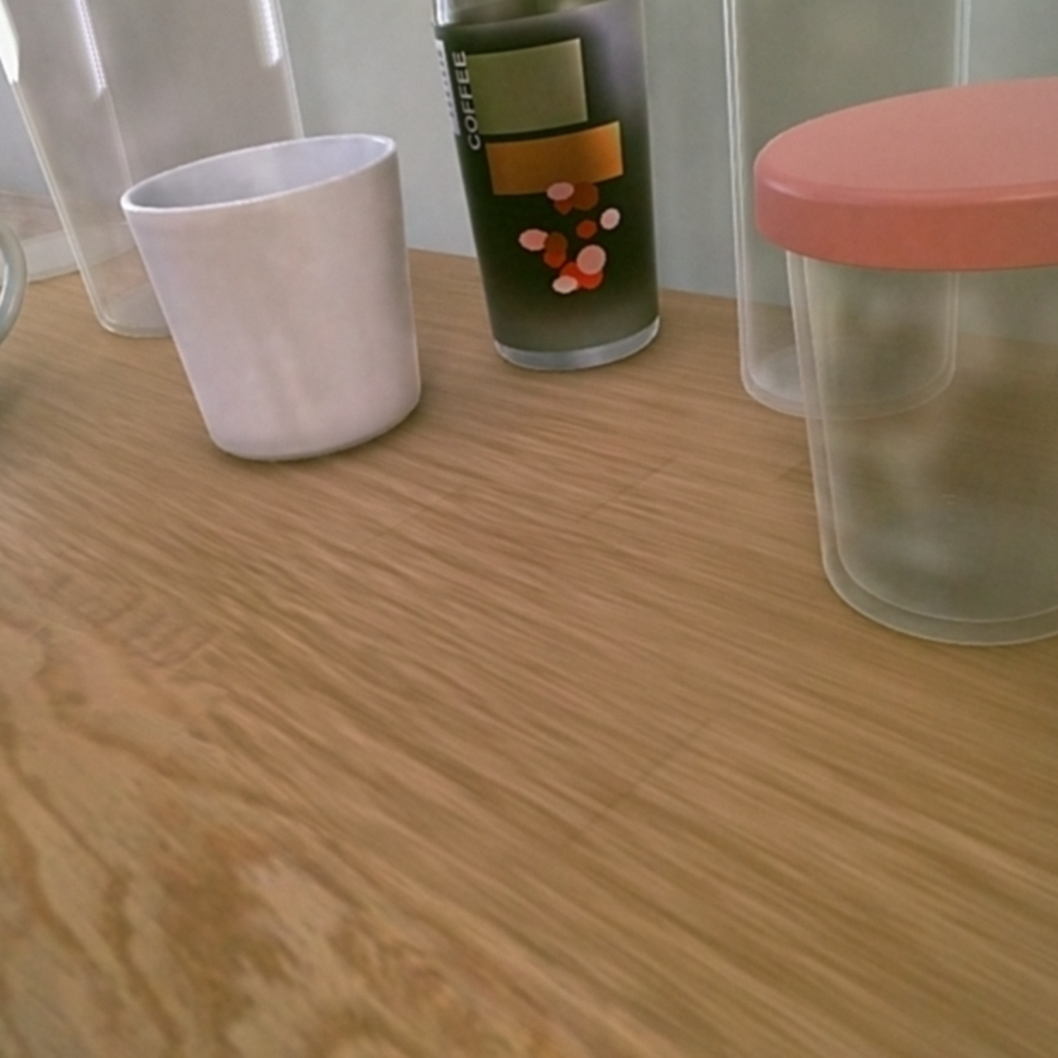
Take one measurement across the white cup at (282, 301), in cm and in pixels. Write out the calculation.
True span ≈ 7.3 cm
Endpoints: (167, 325), (408, 276)
Span in the image = √((408 - 167)² + (325 - 276)²) = 246 px
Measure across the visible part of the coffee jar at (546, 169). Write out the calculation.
True span ≈ 6.0 cm
Endpoints: (461, 174), (651, 164)
Span in the image = √((651 - 461)² + (174 - 164)²) = 190 px
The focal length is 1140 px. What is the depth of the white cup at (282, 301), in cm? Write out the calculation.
Distance from the camera = focal length × true span / span in the image = 1140 × 7.3 / 246 = 33.8 cm
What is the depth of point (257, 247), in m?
0.311
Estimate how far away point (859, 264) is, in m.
0.184
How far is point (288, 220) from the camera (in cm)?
30.9
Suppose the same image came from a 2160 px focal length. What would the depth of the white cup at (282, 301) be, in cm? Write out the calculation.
Distance from the camera = focal length × true span / span in the image = 2160 × 7.3 / 246 = 64.1 cm
